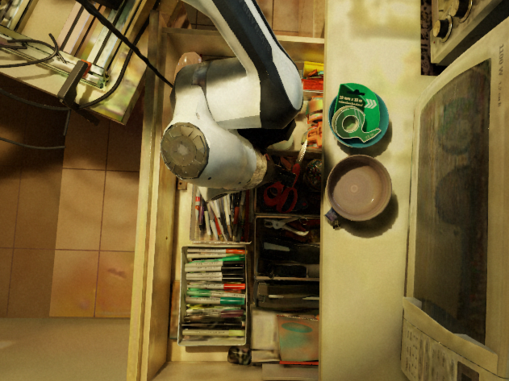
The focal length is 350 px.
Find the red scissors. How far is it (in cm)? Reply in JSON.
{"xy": [277, 200], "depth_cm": 84.5}
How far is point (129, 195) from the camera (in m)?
1.565
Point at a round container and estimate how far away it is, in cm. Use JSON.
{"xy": [352, 193], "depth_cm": 65.4}
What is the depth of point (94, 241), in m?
1.537
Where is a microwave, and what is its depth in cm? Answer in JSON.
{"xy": [505, 105], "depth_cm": 41.3}
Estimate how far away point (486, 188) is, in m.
0.434
